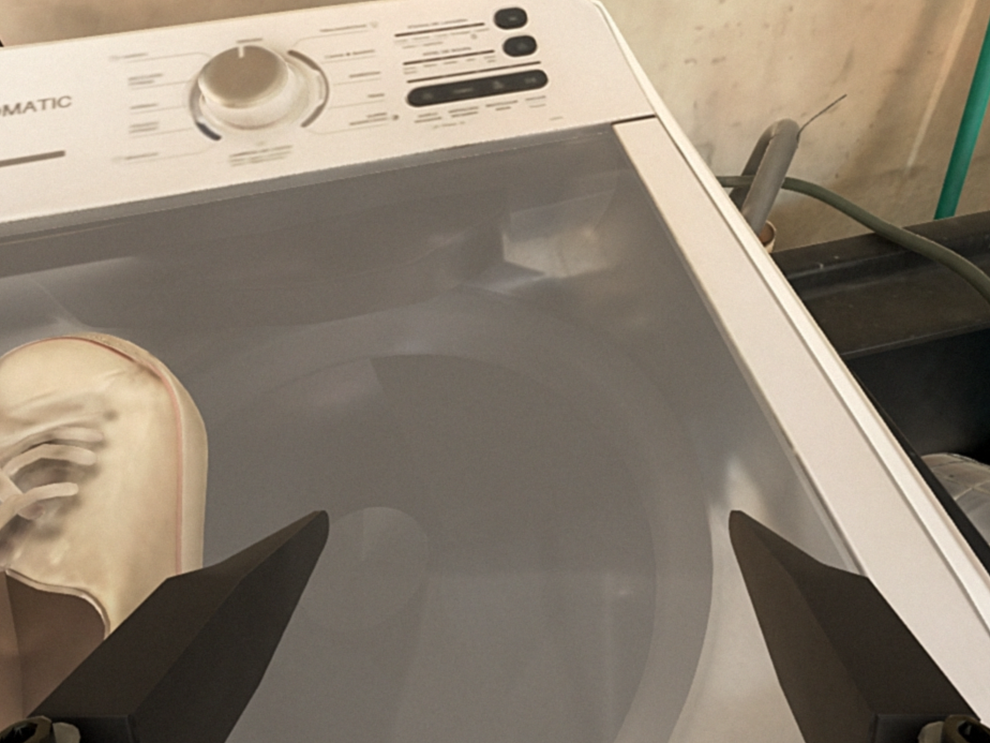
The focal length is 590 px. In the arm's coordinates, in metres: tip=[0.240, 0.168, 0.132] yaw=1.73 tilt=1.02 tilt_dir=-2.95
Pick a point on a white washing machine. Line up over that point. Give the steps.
White washing machine: at (407, 78)
Spot straight below the gripper: (553, 647)
Gap right in the picture ≈ -0.106 m
Gap up in the picture ≈ 0.372 m
Picture right, in the arm's axes = (cos(yaw), sin(yaw)) = (cos(1.73), sin(1.73)) = (-0.159, 0.987)
Picture up, in the arm's axes = (-sin(yaw), cos(yaw)) = (-0.987, -0.159)
Move = gap right × picture right + gap up × picture up = -0.106 × (-0.159, 0.987) + 0.372 × (-0.987, -0.159) = (-0.350, -0.164) m
Target = tip + move = (0.240, 0.168) + (-0.350, -0.164) = (-0.110, 0.004) m
Distance to move = √((-0.350)² + (-0.164)²) = 0.387 m
Lined up before the move (within 0.02 m)? 0.387 ≥ 0.02, so no
